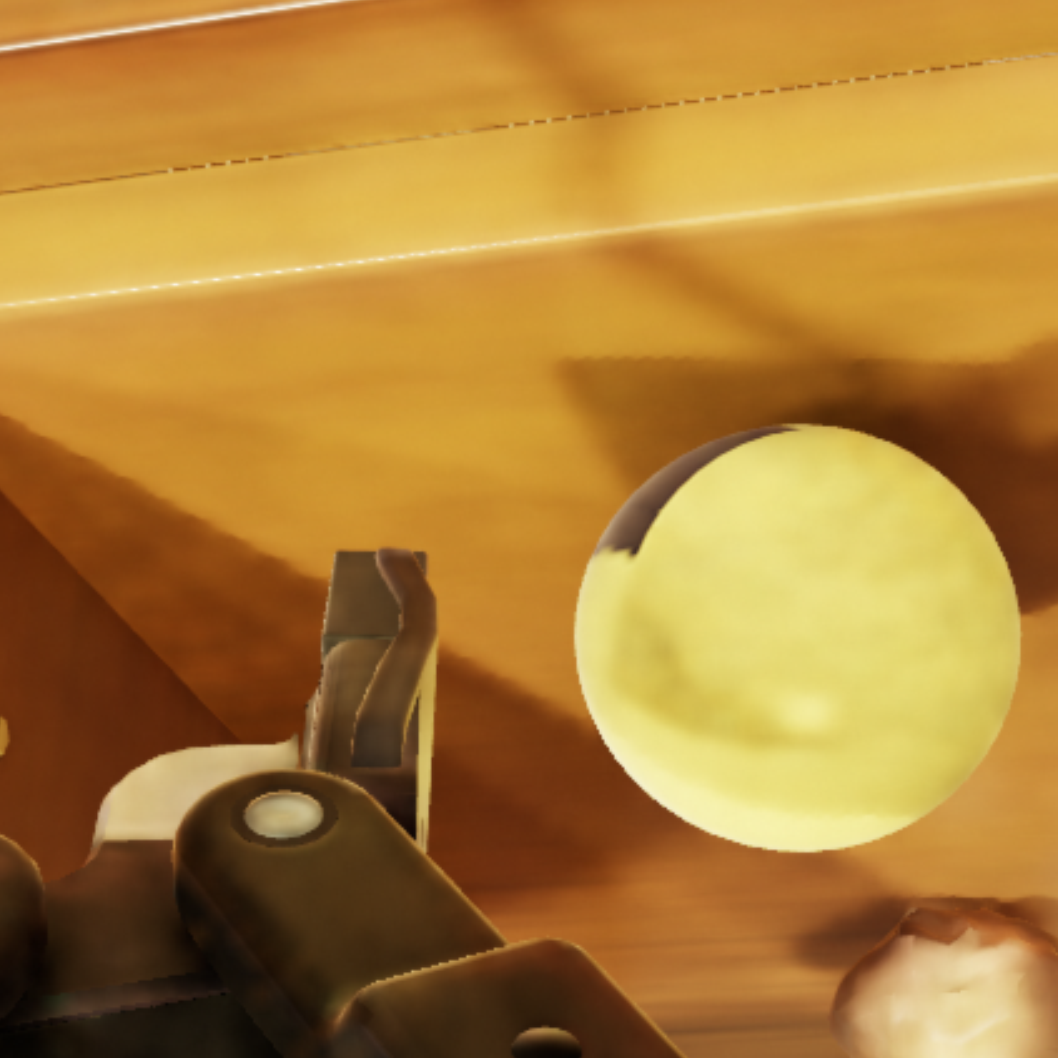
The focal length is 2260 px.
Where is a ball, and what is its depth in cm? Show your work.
Location: (796, 587)
Edge pixels: (574, 638), (1020, 638)
Size in pixels = 1020 − 574 = 446 px
True size ≈ 3.7 cm
Depth = focal length × true size / size in pixels = 2260 × 3.7 / 446 = 18.7 cm
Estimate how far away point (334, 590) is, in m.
0.157
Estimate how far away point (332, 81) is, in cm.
18.0
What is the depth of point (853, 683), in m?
0.174
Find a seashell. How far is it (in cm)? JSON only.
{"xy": [953, 976], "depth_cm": 32.2}
